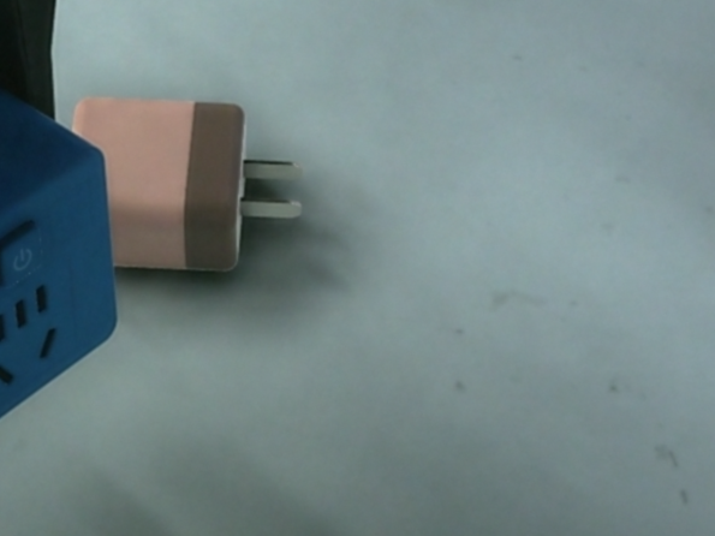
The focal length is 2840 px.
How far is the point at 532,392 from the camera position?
729 mm

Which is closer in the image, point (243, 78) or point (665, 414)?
point (665, 414)

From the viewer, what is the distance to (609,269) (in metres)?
0.753

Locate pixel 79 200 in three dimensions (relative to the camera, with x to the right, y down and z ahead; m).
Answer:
(-0.062, -0.015, 0.634)

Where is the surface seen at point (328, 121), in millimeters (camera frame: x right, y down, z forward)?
(-8, -40, 781)

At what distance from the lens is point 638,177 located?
0.772 metres

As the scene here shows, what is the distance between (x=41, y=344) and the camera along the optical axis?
649 millimetres

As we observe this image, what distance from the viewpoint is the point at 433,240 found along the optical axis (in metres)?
0.758

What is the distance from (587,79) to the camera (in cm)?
79.2

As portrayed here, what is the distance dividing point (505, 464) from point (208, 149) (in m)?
0.113

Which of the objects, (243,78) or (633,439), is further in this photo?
(243,78)

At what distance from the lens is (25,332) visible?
642 millimetres

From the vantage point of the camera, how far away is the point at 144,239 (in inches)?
28.95

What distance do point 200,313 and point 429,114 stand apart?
9.1 cm

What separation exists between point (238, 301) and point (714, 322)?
12.4 cm

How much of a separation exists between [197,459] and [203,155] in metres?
0.081

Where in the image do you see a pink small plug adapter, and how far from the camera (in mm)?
(160, 192), 731 mm
